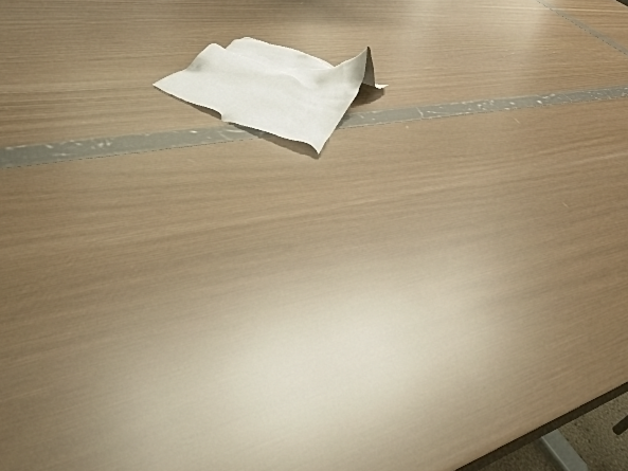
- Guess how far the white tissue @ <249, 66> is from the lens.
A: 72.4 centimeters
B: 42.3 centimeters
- B: 42.3 centimeters
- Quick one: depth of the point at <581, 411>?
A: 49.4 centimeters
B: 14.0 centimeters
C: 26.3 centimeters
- C: 26.3 centimeters
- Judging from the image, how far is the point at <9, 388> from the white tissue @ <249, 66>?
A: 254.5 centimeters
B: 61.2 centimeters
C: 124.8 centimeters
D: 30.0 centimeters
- D: 30.0 centimeters
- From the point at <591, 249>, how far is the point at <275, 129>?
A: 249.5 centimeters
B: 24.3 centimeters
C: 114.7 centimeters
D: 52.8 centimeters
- B: 24.3 centimeters
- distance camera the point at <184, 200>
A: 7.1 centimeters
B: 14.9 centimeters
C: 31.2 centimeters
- C: 31.2 centimeters
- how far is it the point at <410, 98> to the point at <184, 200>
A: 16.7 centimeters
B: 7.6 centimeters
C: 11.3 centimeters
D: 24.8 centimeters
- D: 24.8 centimeters
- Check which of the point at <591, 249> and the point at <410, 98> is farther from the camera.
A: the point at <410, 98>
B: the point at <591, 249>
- A: the point at <410, 98>
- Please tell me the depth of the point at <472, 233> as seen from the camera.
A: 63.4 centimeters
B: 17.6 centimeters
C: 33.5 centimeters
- C: 33.5 centimeters
